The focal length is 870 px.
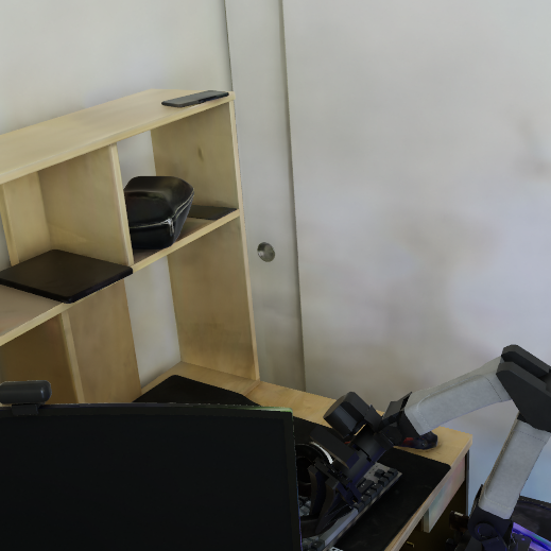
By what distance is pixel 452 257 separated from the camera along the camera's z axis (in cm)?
222.8

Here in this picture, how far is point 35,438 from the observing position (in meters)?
1.177

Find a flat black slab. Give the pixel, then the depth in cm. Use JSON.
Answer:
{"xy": [54, 267], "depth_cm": 176.9}

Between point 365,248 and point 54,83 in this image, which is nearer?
point 54,83

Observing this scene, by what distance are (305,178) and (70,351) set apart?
956 mm

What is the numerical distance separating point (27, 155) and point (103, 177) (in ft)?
0.627

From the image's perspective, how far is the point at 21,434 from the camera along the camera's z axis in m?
1.175

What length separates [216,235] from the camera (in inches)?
84.51

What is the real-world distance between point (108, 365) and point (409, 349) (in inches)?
32.83

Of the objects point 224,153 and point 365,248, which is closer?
point 224,153

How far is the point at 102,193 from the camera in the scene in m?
1.738

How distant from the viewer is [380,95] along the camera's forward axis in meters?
2.172

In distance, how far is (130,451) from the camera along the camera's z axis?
3.843 ft

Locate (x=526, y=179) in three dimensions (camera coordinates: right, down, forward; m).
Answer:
(0.588, -0.224, 2.053)

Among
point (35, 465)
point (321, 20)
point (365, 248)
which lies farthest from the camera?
point (365, 248)

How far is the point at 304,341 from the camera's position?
259.4 centimetres

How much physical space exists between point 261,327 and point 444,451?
931 mm

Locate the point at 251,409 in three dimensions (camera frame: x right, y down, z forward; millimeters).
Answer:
(-32, 173, 1117)
